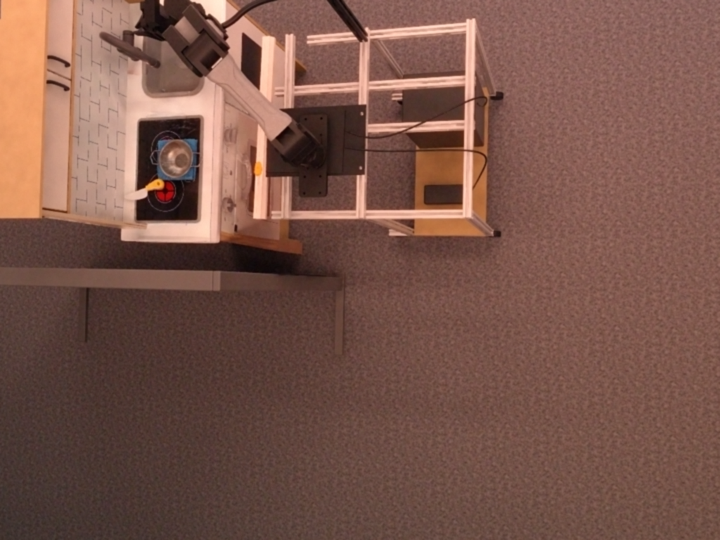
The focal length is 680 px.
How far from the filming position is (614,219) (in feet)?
6.853

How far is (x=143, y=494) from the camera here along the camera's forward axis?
8.231 feet

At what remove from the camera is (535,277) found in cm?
214.8

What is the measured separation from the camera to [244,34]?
1896 millimetres

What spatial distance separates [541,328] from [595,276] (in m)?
0.229

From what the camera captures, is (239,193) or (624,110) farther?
(624,110)

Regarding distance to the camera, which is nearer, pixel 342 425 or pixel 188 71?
pixel 188 71

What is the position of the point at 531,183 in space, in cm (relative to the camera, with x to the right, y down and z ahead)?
(54.3, -27.2, 215.9)

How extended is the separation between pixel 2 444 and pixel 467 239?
1.978 metres

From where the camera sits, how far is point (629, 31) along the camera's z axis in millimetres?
2092

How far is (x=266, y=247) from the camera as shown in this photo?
2.070 metres

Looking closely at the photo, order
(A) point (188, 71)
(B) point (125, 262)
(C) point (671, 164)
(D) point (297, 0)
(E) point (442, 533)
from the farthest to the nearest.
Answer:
(B) point (125, 262) → (D) point (297, 0) → (E) point (442, 533) → (C) point (671, 164) → (A) point (188, 71)

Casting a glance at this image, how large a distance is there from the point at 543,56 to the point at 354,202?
764mm

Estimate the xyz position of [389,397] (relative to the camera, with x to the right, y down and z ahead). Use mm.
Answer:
(97, 423, 2267)

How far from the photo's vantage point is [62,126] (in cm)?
150.6

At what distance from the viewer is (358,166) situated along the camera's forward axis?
164.3 cm

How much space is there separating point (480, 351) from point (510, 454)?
0.336 metres
